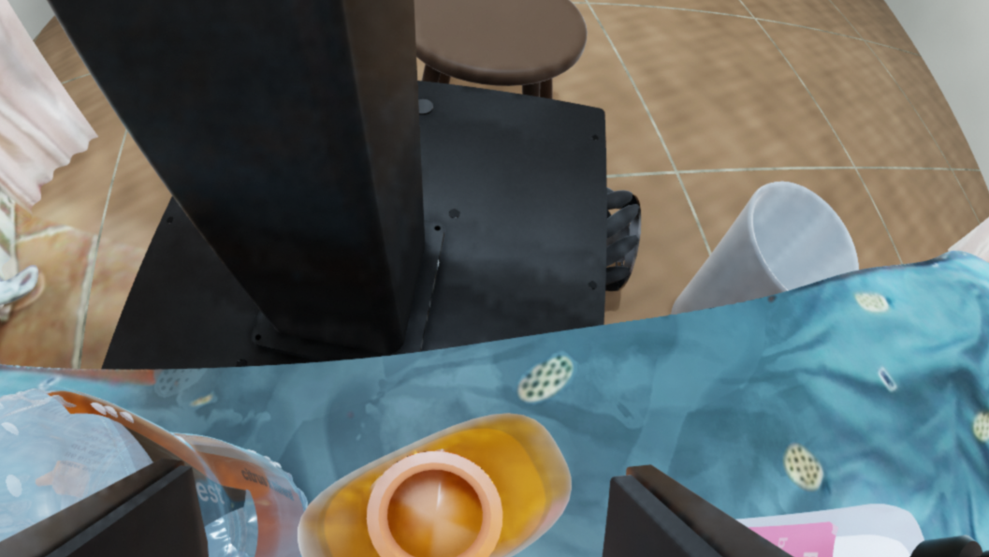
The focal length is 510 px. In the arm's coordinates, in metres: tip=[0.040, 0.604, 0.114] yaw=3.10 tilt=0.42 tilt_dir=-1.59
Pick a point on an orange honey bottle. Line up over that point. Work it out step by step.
Orange honey bottle: at (458, 512)
Where the gripper would land: (409, 540)
Gap right in the image ≈ 0.010 m
Gap up in the image ≈ 0.005 m
Image right, in the arm's axes = (cos(yaw), sin(yaw)) = (cos(3.10), sin(3.10)) = (-0.999, 0.042)
Image up, in the arm's axes = (-sin(yaw), cos(yaw)) = (-0.042, -0.999)
Move = gap right · image right + gap up · image up = 0.010 · (-0.999, 0.042) + 0.005 · (-0.042, -0.999) = (-0.010, -0.005) m
New position = tip + move = (0.040, 0.604) + (-0.010, -0.005) = (0.030, 0.599) m
Distance to move = √((-0.010)² + (-0.005)²) = 0.011 m
Already lined up (within 0.02 m)? 0.011 < 0.02, so yes
